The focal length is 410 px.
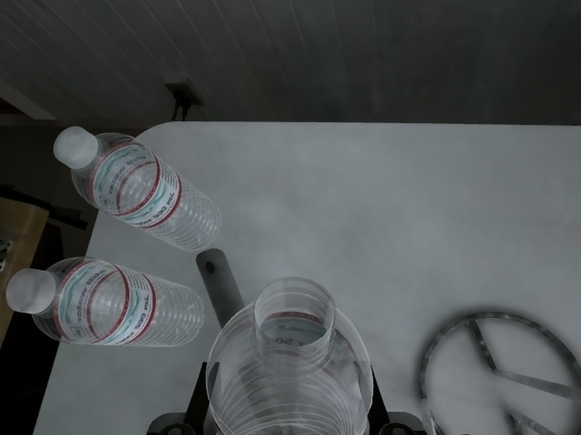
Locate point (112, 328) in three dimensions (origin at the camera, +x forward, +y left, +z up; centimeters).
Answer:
(29.2, 12.7, -8.0)

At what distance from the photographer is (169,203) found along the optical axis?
0.347 meters

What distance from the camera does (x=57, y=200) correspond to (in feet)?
4.908

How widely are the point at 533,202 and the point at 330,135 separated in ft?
0.679

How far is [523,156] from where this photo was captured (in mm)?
395

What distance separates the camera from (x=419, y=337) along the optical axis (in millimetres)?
367

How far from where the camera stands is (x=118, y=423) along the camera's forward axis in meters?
0.411

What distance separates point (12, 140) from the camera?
64.96 inches

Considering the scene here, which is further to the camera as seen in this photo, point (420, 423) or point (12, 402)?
point (12, 402)

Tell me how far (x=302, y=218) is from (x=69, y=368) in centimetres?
30.3

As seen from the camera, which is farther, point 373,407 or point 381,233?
point 381,233

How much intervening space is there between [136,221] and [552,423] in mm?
371

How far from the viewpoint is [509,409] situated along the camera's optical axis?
32.4 cm

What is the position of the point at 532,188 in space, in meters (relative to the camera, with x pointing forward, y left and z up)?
(0.384, -0.223, 0.027)

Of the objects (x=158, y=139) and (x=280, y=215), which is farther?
(x=158, y=139)

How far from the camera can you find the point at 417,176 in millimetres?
414

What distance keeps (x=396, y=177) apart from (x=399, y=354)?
17.2cm

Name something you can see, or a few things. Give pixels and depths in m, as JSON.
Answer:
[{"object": "water bottle", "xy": [120, 177], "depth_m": 0.297}, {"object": "silver pot", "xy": [213, 261], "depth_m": 0.319}]
